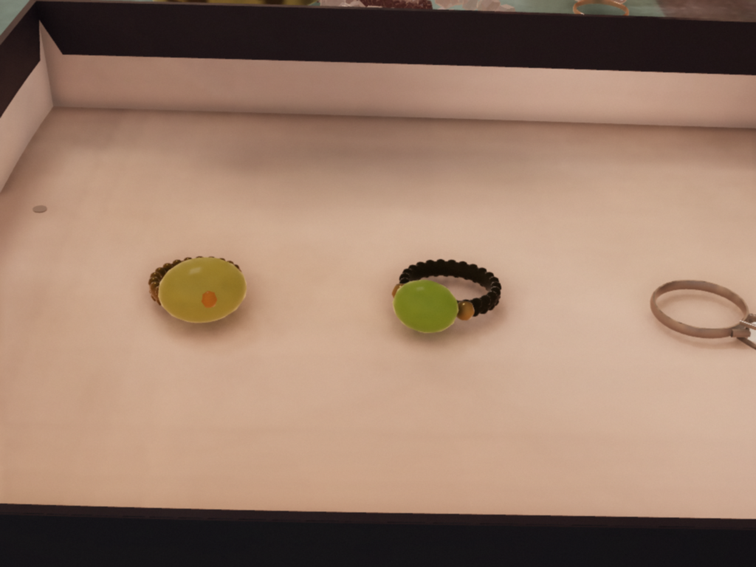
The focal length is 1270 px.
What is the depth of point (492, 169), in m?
0.309
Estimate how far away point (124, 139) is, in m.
0.317
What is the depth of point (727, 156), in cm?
32.0
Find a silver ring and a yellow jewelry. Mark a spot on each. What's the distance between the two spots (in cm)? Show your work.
Silver ring: at (699, 333), depth ≈ 24.5 cm
Yellow jewelry: at (194, 289), depth ≈ 23.7 cm
Gap across the image ≈ 9.7 cm
Depth gap = 24.5 - 23.7 = 0.8 cm
Straight-line distance = √(gap across the image² + depth gap²) = √(9.7² + 0.8²) = 9.7 cm
